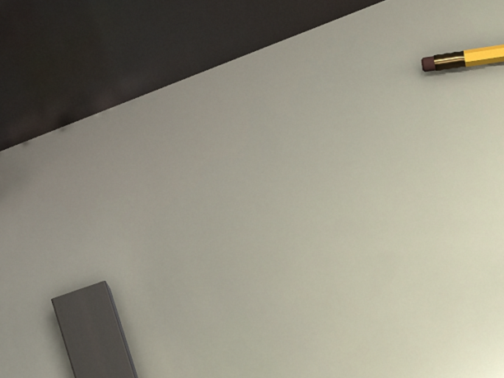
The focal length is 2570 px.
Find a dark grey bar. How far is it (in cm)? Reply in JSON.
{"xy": [99, 349], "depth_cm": 114.5}
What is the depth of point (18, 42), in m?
1.214
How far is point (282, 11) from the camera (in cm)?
121.0
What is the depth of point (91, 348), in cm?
114.5
